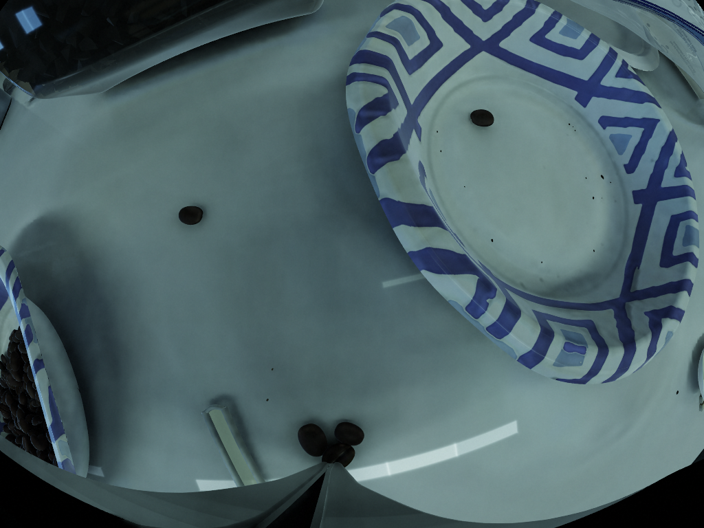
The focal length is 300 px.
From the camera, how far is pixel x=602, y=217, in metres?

roughly 0.097 m

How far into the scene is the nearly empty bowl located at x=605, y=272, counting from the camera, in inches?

roughly 3.5 in

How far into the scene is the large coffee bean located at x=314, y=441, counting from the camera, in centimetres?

roughly 8.1 cm

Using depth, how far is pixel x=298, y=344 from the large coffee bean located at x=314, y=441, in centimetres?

roughly 3.2 cm

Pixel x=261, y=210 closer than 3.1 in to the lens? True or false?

false

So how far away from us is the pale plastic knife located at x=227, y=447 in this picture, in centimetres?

roughly 8.2 cm

